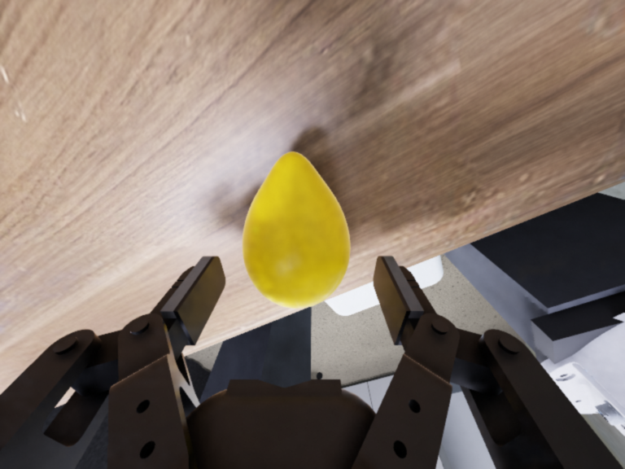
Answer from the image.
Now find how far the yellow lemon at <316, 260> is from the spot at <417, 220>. It comes to 91 mm.
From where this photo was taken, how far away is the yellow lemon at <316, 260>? I'd estimate 87 mm.
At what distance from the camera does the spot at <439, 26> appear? About 90 mm from the camera.
